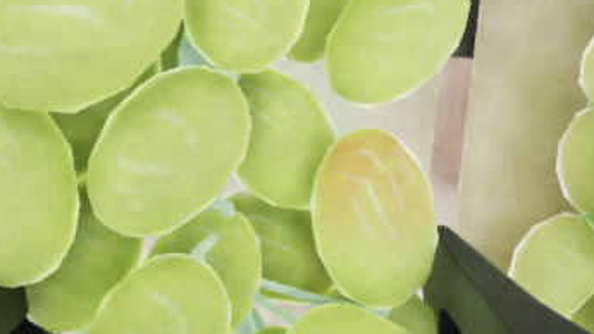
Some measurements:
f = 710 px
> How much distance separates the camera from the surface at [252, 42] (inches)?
3.7 inches
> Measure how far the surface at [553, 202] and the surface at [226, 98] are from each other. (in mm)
130 millimetres
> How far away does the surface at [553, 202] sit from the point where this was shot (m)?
0.197 metres
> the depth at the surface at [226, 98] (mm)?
98 millimetres
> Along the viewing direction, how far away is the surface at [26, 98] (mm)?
84 millimetres
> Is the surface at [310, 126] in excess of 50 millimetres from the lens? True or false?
True
